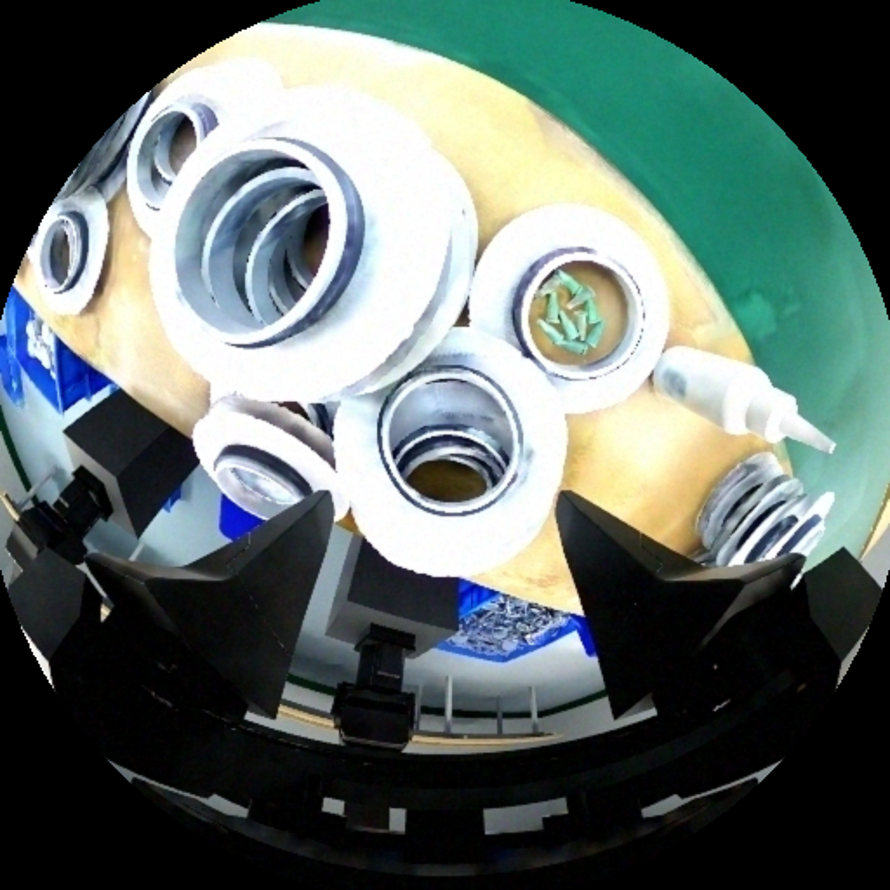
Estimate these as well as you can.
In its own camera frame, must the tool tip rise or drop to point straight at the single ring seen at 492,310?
up
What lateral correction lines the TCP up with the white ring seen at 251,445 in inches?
left by 4.1
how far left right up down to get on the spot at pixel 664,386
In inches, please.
right by 4.7, then up by 1.3
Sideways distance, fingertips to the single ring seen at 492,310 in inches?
right by 0.9
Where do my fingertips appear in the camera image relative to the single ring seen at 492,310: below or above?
below
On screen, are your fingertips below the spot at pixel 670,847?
no
